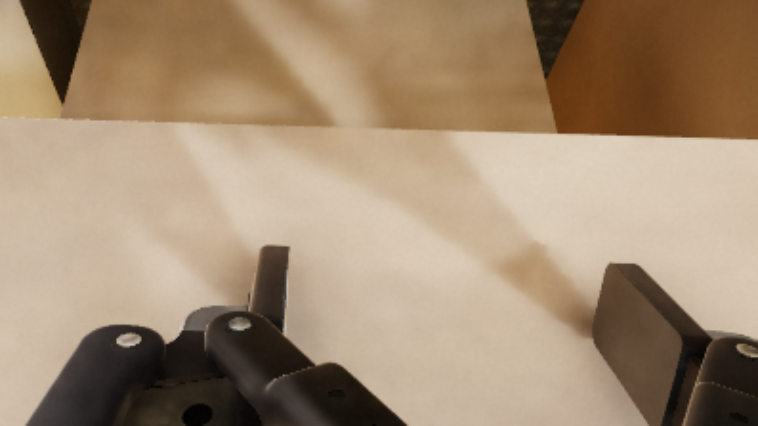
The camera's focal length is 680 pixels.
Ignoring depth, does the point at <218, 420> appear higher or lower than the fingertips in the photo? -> The point at <218, 420> is lower in the photo.
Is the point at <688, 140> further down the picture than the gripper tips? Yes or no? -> No.
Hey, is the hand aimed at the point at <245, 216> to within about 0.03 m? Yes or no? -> No.
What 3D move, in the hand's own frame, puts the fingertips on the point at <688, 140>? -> About 0.078 m right, 0.024 m up and 0.043 m forward.
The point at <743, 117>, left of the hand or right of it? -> Right, I think.
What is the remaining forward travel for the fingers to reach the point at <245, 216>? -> Looks like 0.013 m.
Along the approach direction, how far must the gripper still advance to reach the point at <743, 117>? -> Looks like 0.291 m.
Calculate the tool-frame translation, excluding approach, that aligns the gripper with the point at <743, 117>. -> The in-plane displacement from the gripper axis to the point at <743, 117> amounts to 0.242 m right and 0.022 m down.
